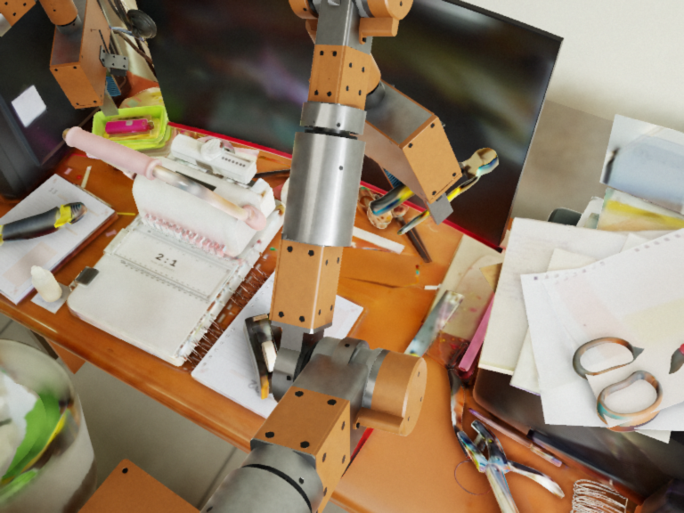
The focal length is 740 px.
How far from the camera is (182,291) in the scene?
109.9 centimetres

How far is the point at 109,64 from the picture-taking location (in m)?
1.12

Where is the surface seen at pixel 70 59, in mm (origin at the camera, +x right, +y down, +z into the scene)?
(-379, -276, 1028)

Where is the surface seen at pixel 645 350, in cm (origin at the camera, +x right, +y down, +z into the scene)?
(31.6, 9.8, 76.7)

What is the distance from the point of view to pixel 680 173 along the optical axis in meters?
0.89

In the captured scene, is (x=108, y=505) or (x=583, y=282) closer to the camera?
(x=583, y=282)

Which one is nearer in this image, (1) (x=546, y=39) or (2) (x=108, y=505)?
(1) (x=546, y=39)

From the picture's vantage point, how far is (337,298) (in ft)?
3.62

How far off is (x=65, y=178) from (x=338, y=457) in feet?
3.02

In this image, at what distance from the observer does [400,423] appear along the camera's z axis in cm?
54.6

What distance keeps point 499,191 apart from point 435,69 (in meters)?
0.18

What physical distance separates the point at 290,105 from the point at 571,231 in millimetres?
449

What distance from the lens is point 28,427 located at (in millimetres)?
1357

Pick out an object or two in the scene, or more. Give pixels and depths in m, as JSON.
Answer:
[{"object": "white ring bound planner", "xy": [228, 352], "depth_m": 1.051}, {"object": "loose paper sheet", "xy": [622, 298], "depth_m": 0.809}, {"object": "long ruler", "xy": [436, 324], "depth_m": 1.073}, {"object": "scissors", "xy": [600, 407], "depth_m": 0.729}]

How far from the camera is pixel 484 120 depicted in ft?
2.95

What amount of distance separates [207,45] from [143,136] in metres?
0.25

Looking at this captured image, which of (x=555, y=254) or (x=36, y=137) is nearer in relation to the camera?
(x=555, y=254)

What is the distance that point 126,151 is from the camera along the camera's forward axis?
0.91m
